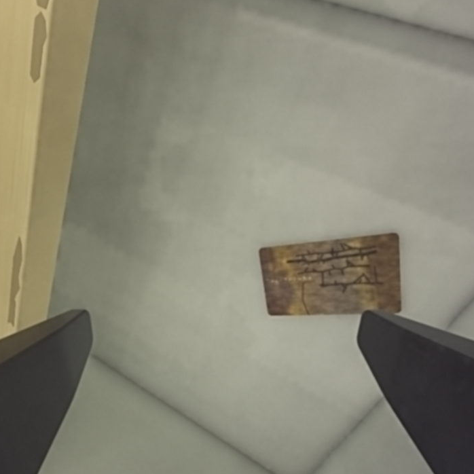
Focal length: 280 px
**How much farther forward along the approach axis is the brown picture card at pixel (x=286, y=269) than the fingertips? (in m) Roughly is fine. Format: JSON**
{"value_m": 0.12}

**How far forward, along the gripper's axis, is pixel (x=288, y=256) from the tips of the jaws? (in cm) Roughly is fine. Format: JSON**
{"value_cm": 12}

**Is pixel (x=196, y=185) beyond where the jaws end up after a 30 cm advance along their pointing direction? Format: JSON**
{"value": false}

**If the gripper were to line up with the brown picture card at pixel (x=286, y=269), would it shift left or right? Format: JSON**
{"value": "right"}

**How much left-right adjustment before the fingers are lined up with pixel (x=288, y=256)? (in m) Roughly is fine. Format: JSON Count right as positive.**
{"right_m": 0.06}

